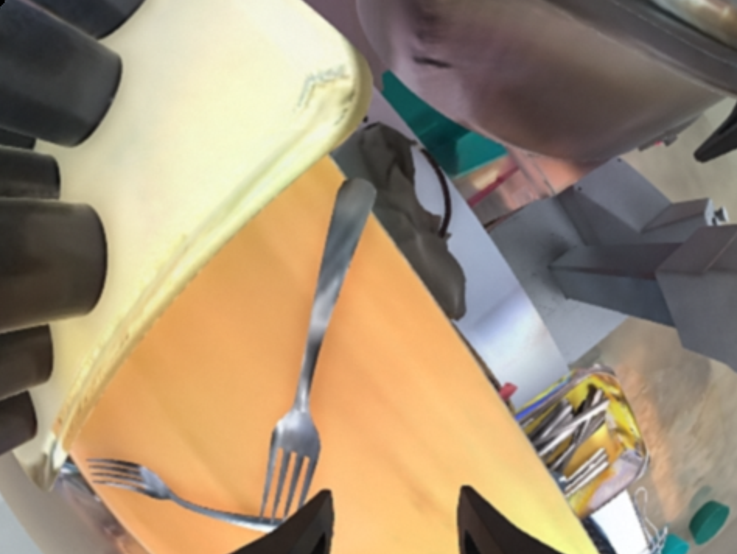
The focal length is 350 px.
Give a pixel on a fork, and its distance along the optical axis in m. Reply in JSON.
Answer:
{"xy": [289, 439], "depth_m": 0.157}

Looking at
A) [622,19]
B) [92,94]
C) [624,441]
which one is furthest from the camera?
[624,441]

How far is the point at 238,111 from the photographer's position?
5.87 inches

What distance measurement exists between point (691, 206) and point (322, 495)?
94.1 cm

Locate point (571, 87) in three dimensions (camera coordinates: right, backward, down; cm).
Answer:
(13.2, -18.3, -13.3)

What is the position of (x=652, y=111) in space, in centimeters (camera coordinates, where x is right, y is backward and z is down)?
(19.9, -17.1, -12.8)

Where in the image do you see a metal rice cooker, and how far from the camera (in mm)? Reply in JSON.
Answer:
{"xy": [439, 25], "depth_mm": 195}

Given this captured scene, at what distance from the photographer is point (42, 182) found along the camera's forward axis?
0.484ft

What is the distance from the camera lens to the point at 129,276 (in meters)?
0.160

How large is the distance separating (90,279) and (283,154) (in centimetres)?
12.6

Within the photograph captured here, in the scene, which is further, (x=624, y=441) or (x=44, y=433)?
(x=624, y=441)

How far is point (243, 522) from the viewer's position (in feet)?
0.515

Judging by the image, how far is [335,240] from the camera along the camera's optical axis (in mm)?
147

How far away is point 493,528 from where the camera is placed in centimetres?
6.0

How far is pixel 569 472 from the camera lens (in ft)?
1.193

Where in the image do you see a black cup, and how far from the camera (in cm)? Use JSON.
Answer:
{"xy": [90, 70], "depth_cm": 12.9}

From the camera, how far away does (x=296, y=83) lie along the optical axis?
0.478ft

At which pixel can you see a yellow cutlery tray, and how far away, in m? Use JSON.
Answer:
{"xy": [618, 430], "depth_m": 0.348}

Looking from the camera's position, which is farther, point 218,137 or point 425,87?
point 425,87

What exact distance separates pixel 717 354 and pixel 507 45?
52.0 centimetres

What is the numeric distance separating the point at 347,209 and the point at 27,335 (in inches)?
8.89
